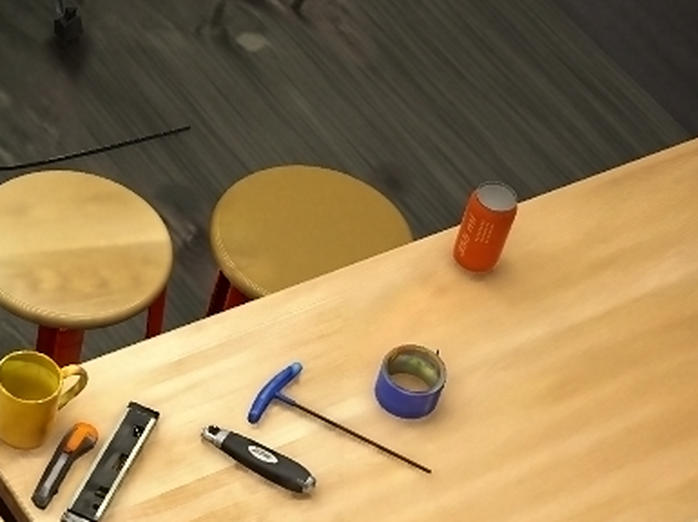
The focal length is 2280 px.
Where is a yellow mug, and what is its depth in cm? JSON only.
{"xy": [29, 410], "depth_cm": 287.8}
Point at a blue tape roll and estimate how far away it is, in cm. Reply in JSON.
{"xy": [394, 397], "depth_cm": 302.0}
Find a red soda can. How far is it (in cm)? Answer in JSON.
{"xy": [483, 240], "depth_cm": 316.7}
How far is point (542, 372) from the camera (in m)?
3.117
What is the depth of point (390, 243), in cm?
368.9
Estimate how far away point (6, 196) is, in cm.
367.7
